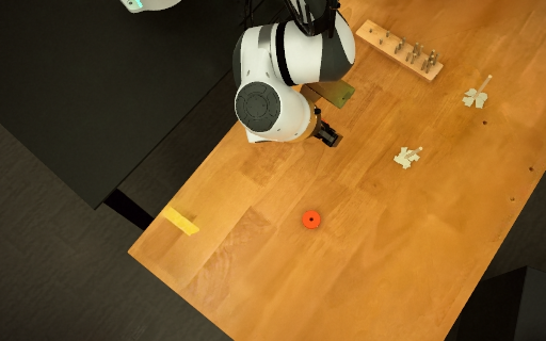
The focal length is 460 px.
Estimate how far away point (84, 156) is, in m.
1.04
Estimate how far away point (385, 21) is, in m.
1.11
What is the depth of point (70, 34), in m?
1.16
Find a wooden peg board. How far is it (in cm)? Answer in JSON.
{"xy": [395, 50], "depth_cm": 105.1}
